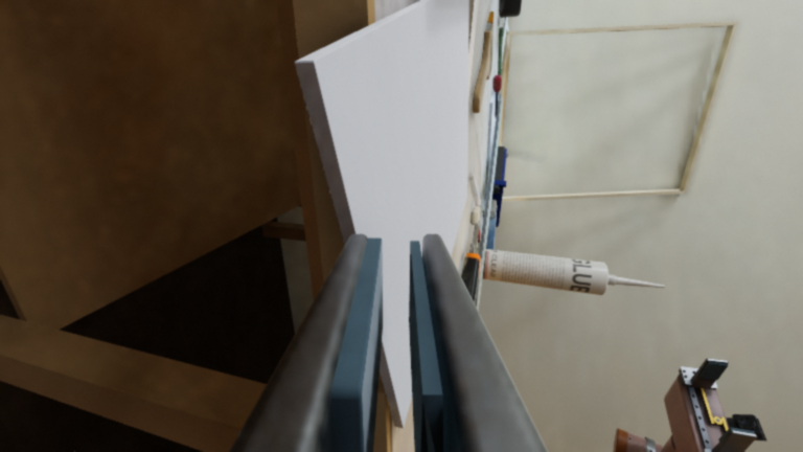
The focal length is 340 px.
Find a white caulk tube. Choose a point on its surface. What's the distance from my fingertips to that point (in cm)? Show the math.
Where the fingertips would meet: at (395, 281), depth ≈ 7.8 cm
White caulk tube: at (531, 272), depth ≈ 60.6 cm
Forward = object depth - fingertip depth = 60.6 - 7.8 = 52.8 cm
Right of the fingertips ≈ 23.0 cm
Down from the fingertips ≈ 6.9 cm
Distance = √(forward² + right² + down²) = √(52.8² + 23.0² + 6.9²) = 58.0 cm
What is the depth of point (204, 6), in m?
0.794
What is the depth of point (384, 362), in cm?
13.0
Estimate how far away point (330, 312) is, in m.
0.045
